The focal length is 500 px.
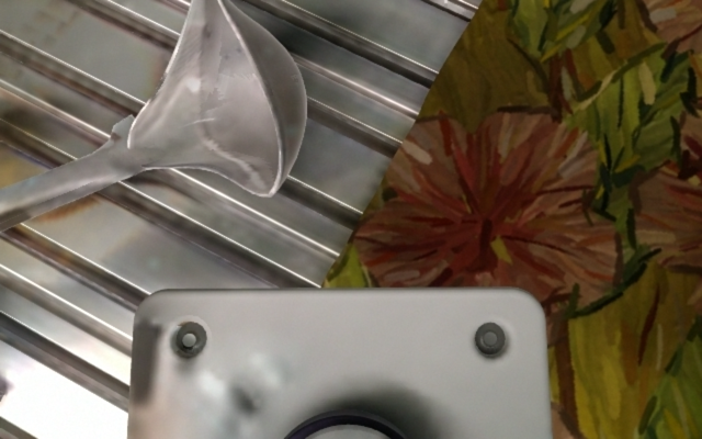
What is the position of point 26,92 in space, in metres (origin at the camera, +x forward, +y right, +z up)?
(0.251, -0.164, 0.064)

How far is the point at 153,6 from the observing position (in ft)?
0.84

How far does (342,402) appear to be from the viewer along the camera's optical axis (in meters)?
0.09

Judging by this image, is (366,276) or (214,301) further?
(366,276)

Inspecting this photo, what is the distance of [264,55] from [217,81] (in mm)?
60

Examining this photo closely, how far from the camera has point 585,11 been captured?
24.4 cm

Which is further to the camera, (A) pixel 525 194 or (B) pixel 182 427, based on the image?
(A) pixel 525 194

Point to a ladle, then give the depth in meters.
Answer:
(249, 135), 0.226 meters

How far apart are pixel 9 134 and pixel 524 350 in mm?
280

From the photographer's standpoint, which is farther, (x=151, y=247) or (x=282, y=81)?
(x=151, y=247)

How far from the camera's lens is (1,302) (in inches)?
9.29

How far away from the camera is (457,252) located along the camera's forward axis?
230 millimetres

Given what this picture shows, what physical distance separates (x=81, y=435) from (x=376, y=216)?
0.17 meters

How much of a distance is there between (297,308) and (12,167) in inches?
8.86

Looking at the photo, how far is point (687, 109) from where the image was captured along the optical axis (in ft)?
0.77

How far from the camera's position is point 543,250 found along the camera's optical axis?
22.9cm

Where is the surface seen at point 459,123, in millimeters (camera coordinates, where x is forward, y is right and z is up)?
(238, 52, 46)

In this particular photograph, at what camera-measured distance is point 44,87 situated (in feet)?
0.82
